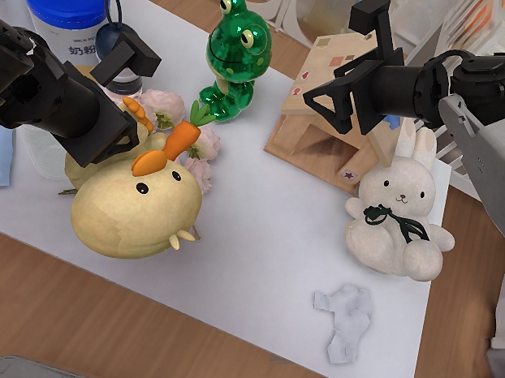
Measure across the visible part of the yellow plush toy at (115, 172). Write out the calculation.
Physical size ≈ 16.5 cm
Opposite edges: (65, 164), (199, 186)
Apparent size = √((199 - 65)² + (186 - 164)²) = 136 px
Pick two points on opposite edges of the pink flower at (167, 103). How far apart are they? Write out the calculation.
Physical size ≈ 5.8 cm
Opposite edges: (154, 112), (180, 96)
Apparent size = √((180 - 154)² + (112 - 96)²) = 31 px
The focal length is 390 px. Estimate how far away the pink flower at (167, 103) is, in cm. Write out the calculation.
Depth = focal length · physical size / apparent size = 390 · 5.8 / 31 = 73.0 cm
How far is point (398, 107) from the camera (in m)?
0.43
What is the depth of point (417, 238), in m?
0.77
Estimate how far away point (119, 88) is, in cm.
73.9
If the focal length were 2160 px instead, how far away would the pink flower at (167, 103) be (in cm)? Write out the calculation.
Depth = focal length · physical size / apparent size = 2160 · 5.8 / 31 = 404.1 cm
